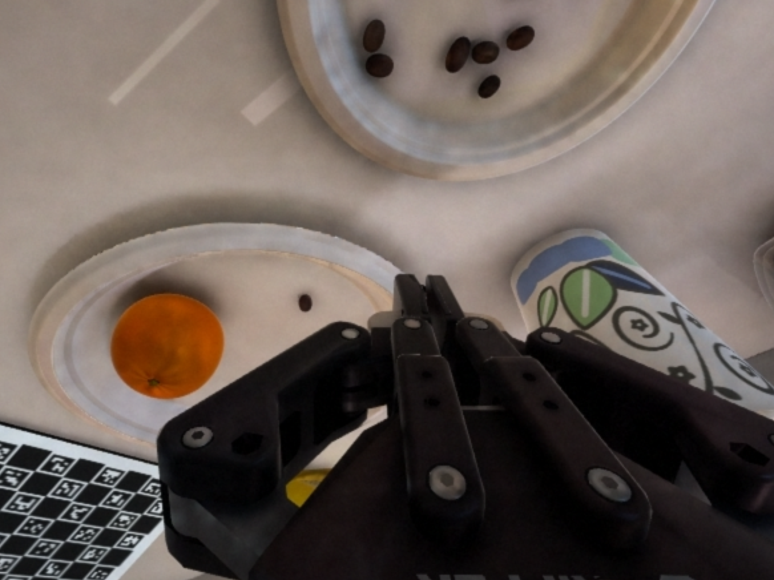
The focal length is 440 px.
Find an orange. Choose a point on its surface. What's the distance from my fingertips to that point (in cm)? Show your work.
Where the fingertips would meet: pixel (417, 299), depth ≈ 17.2 cm
Orange: pixel (166, 343), depth ≈ 20.3 cm
Ahead = object depth - fingertip depth = 20.3 - 17.2 = 3.1 cm
Right of the fingertips ≈ -11.0 cm
Down from the fingertips ≈ 2.5 cm
Straight-line distance = √(ahead² + right² + down²) = √(3.1² + (-11.0)² + 2.5²) = 11.7 cm
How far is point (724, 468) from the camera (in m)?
0.081
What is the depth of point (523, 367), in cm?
9.9
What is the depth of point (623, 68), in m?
0.171
